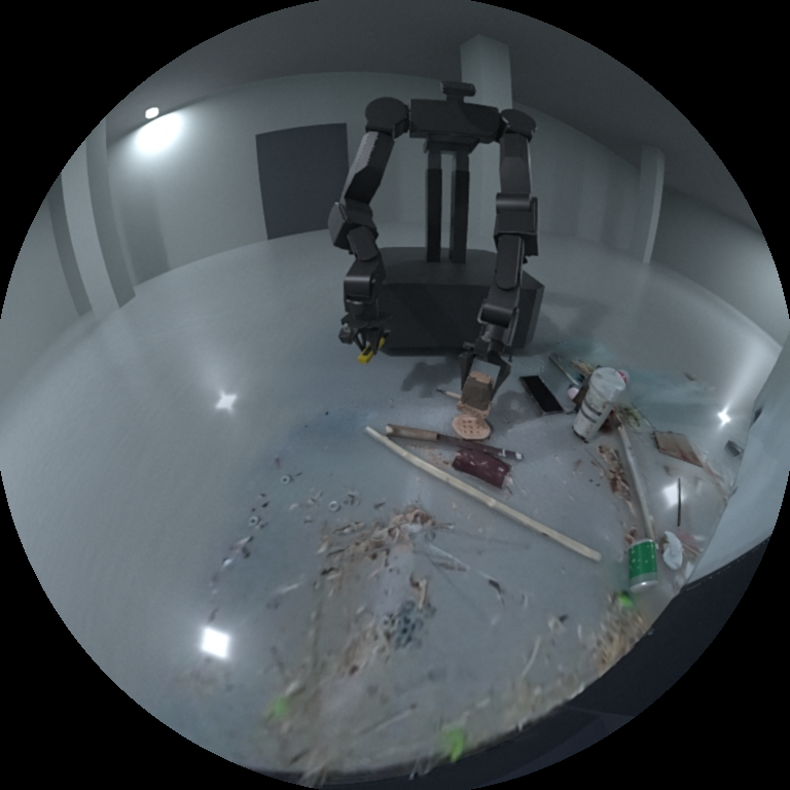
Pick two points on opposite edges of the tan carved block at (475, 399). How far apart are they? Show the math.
Actual size ≈ 9.5 cm
Edges: (470, 415), (486, 373)
Size in the image = √((486 - 470)² + (415 - 373)²) = 45 px
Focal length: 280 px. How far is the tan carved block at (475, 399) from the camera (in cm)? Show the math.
Depth = focal length · actual size / size in the image = 280 · 9.5 / 45 = 59.1 cm
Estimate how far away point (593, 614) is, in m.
0.288
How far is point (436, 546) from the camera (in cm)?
43.8
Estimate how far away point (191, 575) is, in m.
0.357
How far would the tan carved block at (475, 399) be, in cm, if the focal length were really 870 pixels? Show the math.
Depth = focal length · actual size / size in the image = 870 · 9.5 / 45 = 183.7 cm
